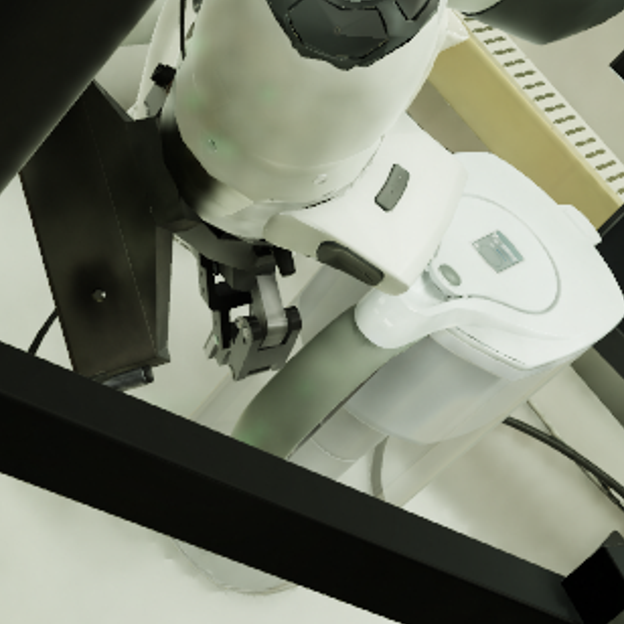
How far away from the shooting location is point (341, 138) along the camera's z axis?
0.711 metres

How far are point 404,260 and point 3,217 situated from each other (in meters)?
0.501

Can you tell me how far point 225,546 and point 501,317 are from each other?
0.517 m

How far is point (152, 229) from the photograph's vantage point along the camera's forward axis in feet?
2.629

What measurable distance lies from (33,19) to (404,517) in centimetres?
20.3

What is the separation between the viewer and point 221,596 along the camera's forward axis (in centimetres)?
112.8

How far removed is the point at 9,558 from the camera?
104.0 cm

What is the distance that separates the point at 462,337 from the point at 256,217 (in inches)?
9.12

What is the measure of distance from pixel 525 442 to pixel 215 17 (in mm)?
833

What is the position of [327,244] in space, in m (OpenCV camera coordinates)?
(0.006, -0.028, 0.795)

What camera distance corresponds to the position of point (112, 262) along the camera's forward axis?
79.9 cm

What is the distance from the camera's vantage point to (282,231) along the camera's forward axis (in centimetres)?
79.5

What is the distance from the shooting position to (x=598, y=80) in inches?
62.30

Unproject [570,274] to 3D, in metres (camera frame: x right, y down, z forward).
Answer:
(0.145, -0.021, 1.075)

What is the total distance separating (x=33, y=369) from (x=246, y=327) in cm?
40.8

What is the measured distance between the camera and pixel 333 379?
3.178 feet

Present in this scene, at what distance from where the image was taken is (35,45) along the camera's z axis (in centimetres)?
38.0

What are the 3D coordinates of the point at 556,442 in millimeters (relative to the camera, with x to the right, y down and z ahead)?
(187, 100, 1466)
